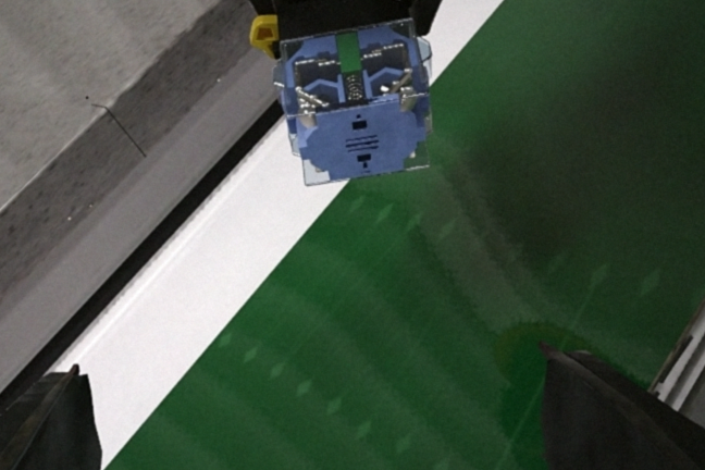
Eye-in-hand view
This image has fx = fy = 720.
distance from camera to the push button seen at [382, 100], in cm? Around 15.3 cm.
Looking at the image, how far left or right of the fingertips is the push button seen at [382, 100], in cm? Should be 1.5 cm right.
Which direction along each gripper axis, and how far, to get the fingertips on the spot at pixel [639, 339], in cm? Move the gripper 8.6 cm right, 2.6 cm down and 6.3 cm forward.
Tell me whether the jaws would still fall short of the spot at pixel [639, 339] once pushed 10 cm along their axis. nope
